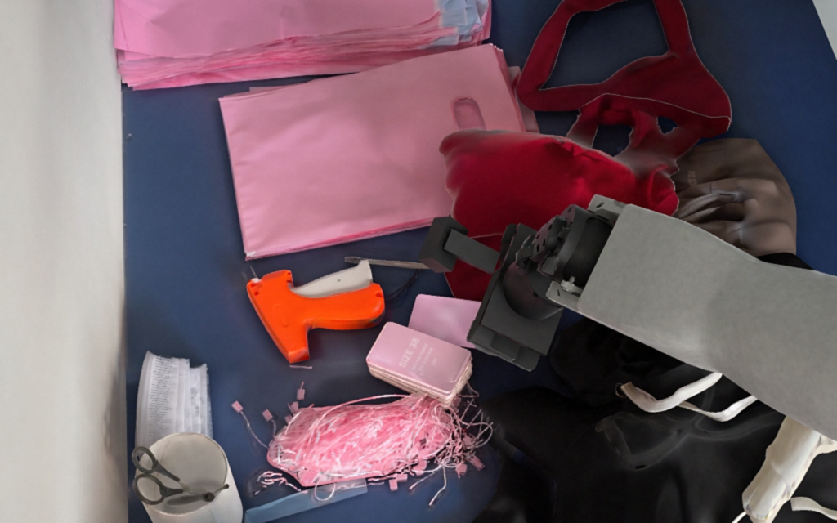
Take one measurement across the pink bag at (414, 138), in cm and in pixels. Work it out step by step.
Physical size ≈ 30.3 cm
Endpoints: (232, 176), (517, 118)
Size in the image = √((517 − 232)² + (176 − 118)²) = 291 px
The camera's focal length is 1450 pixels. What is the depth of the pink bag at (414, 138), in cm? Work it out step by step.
Distance = focal length × physical size ÷ size in the image = 1450 × 30.3 ÷ 291 = 151.0 cm
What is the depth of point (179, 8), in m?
1.62
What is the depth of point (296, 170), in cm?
149.6
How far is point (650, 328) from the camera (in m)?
1.04
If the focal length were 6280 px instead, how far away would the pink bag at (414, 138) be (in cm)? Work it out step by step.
Distance = focal length × physical size ÷ size in the image = 6280 × 30.3 ÷ 291 = 653.9 cm
